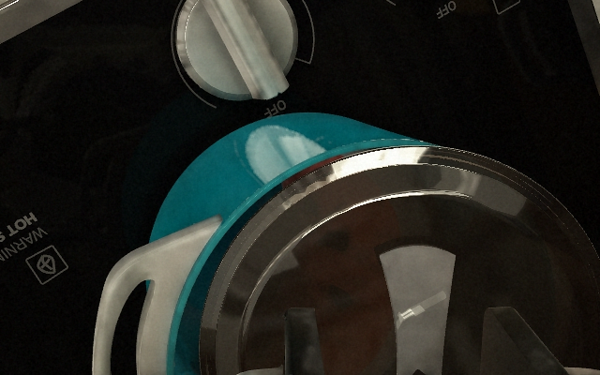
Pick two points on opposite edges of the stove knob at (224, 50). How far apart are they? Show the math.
Real size ≈ 4.1 cm
Opposite edges: (177, 50), (297, 50)
Size in pixels = 297 - 177 = 120 px
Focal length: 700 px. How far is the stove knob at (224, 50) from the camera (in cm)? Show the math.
Depth = focal length · real size / size in pixels = 700 · 4.1 / 120 = 23.9 cm
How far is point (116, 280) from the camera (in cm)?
16.2
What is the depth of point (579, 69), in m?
0.286
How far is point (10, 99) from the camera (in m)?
0.223
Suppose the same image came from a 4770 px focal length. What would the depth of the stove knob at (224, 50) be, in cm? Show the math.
Depth = focal length · real size / size in pixels = 4770 · 4.1 / 120 = 163.0 cm
